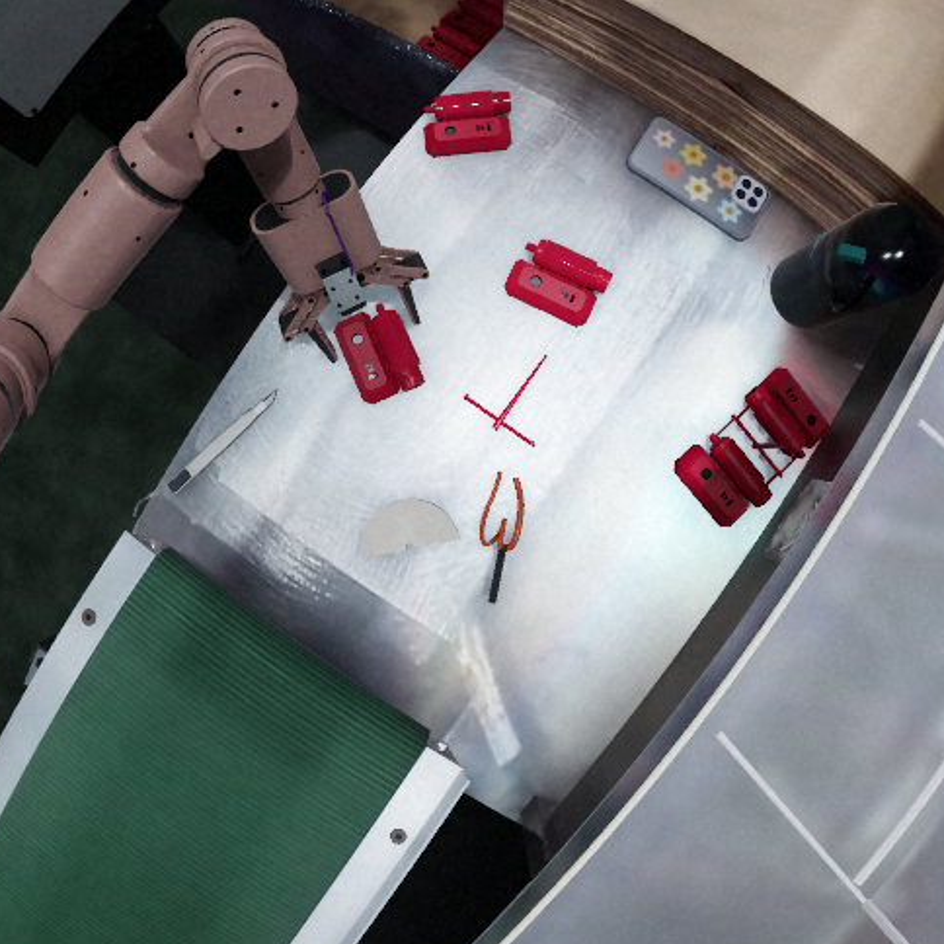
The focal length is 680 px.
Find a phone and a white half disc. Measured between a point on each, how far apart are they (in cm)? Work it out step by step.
Phone: at (673, 176), depth: about 67.2 cm
White half disc: at (404, 527), depth: about 68.3 cm
Difference in the image plane: about 47.4 cm
Depth difference = 68.3 - 67.2 = 1.1 cm
Distance = sqrt(difference in the image plane^2 + depth difference^2) = sqrt(47.4^2 + 1.1^2) = 47.4 cm
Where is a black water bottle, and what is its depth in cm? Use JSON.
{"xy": [826, 275], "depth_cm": 57.1}
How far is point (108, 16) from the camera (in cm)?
46.5
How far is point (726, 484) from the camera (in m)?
0.69
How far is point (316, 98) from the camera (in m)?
1.12
